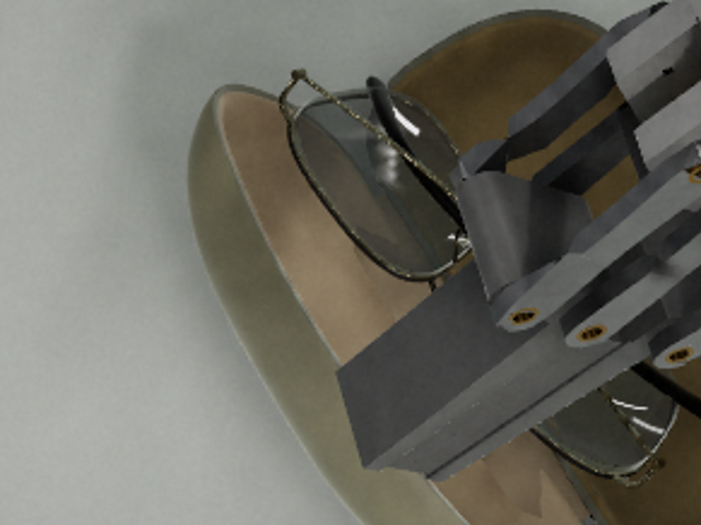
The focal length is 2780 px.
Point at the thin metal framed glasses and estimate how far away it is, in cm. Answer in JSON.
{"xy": [410, 237], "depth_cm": 73.8}
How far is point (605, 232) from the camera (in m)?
0.49
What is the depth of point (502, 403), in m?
0.55
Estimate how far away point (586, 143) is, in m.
0.52
